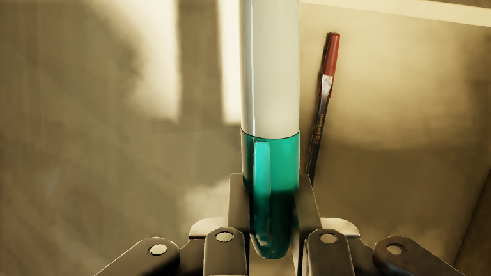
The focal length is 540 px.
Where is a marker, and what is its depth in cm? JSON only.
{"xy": [276, 147], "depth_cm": 17.6}
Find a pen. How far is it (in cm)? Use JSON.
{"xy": [330, 59], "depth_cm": 44.8}
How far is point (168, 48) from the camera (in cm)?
22.2
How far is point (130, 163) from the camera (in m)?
0.245
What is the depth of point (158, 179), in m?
0.250
